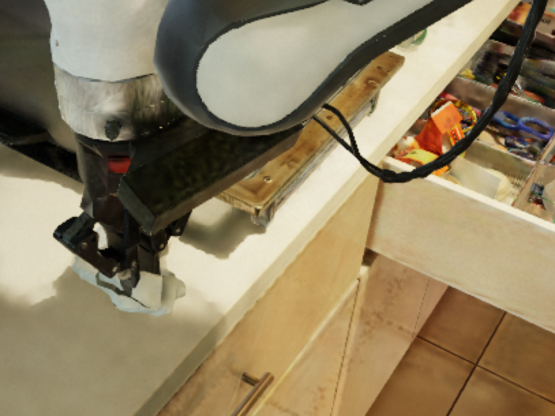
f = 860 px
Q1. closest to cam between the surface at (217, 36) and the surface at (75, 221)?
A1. surface at (217, 36)

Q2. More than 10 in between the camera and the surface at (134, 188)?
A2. Yes.

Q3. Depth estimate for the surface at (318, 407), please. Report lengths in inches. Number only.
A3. 50.6

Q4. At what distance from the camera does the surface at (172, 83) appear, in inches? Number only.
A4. 18.3

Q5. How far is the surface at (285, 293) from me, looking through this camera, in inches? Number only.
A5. 36.2

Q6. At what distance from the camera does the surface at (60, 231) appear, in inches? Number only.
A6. 24.9

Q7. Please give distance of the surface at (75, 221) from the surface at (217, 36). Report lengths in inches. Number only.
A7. 9.9

